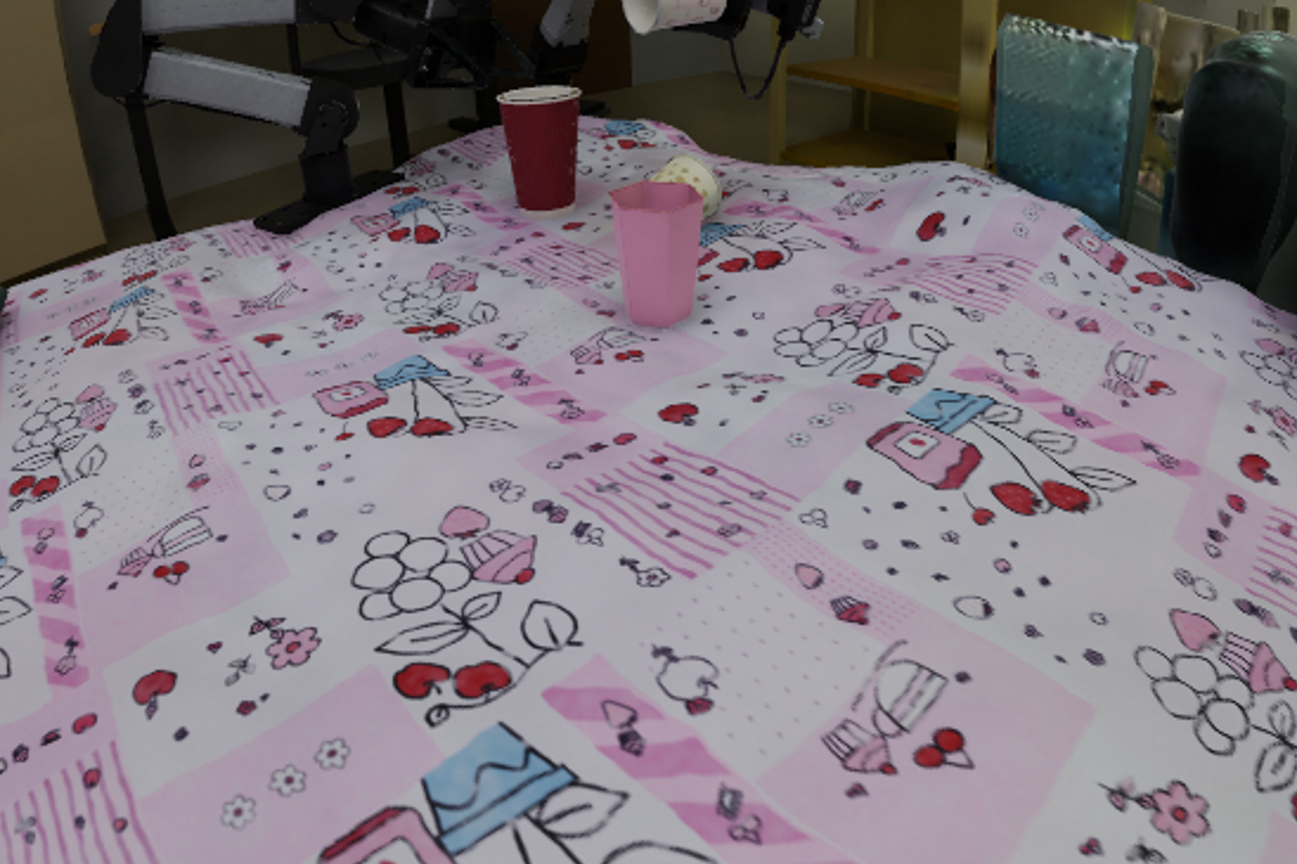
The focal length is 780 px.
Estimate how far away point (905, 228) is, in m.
0.687
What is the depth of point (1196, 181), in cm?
53.4
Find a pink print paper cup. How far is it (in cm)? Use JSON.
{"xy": [682, 3], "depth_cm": 60.3}
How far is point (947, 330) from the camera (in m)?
0.523
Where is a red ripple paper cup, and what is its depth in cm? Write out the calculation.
Location: (552, 173)
Endpoints: (509, 157), (577, 152)
Apparent span = sqrt((577 - 509)**2 + (157 - 152)**2) = 68 px
Real span ~ 7.1 cm
Distance = focal length * real span / apparent span = 780 * 7.1 / 68 = 81.4 cm
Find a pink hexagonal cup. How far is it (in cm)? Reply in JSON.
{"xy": [656, 242], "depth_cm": 54.9}
